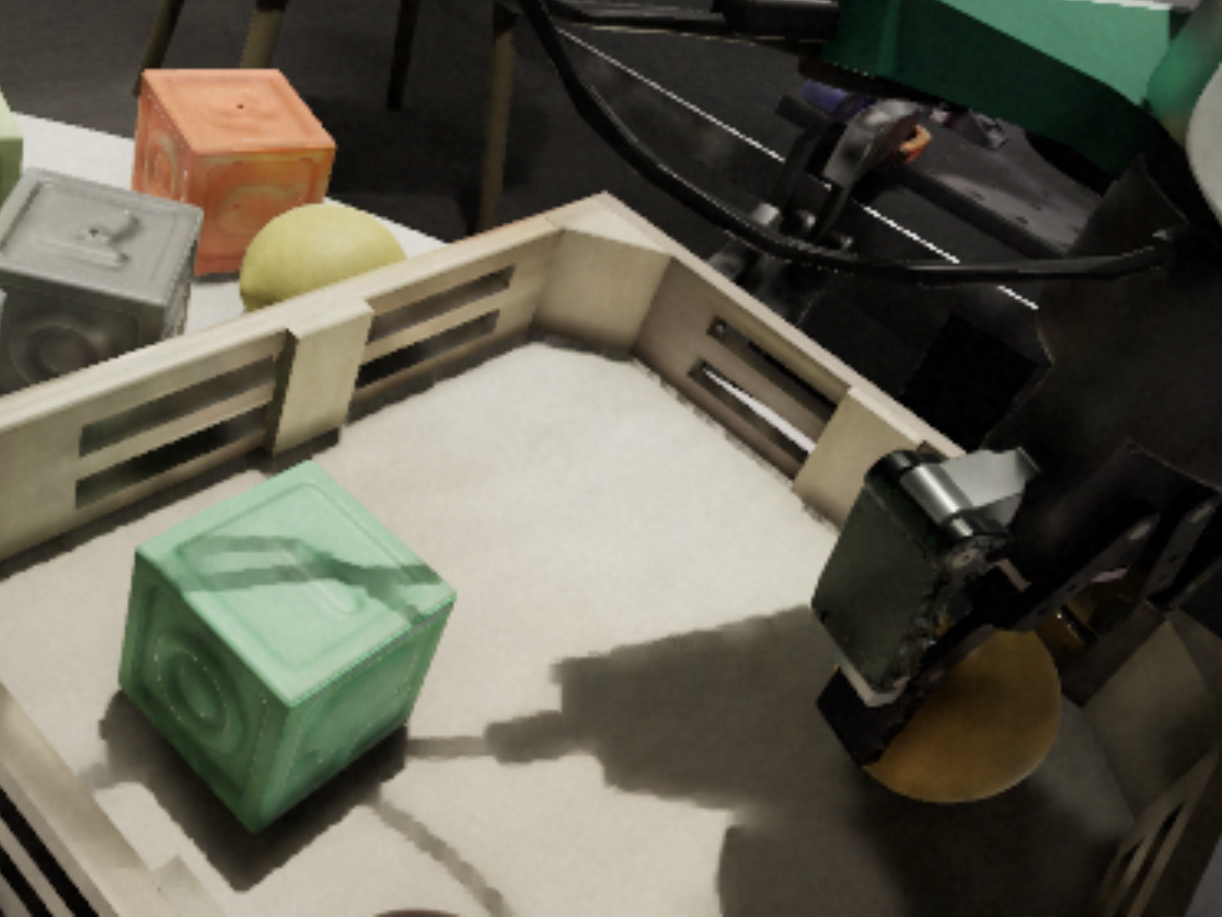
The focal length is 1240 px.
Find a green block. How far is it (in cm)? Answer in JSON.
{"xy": [267, 705], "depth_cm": 26.3}
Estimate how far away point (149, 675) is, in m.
0.30
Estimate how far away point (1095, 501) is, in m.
0.27
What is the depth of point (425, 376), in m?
0.44
